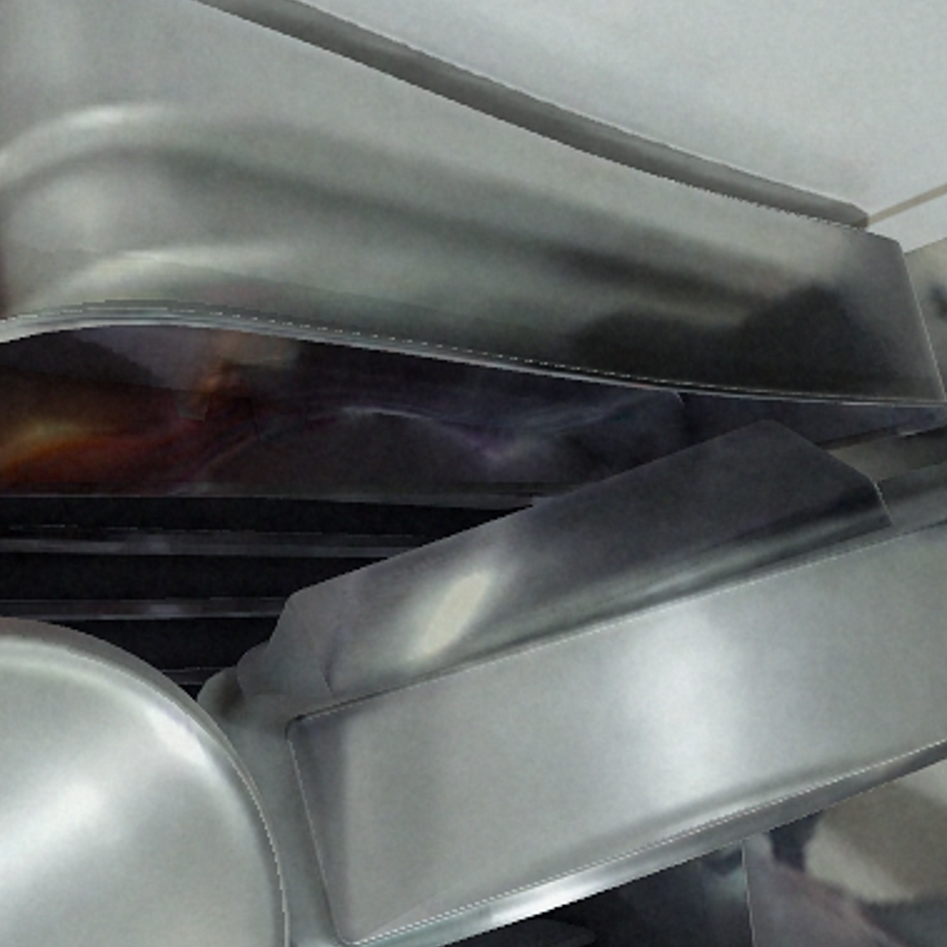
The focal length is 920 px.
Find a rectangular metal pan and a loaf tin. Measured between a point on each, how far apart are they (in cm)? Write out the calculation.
Rectangular metal pan: pixel (835, 690), depth ≈ 23.5 cm
Loaf tin: pixel (433, 590), depth ≈ 25.2 cm
Difference in the image plane ≈ 10.5 cm
Depth difference = 25.2 − 23.5 = 1.7 cm
Distance = √(difference in the image plane² + depth difference²) = √(10.5² + 1.7²) = 10.6 cm
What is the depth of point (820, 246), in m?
0.282
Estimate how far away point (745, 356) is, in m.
0.245
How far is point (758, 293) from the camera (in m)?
0.256
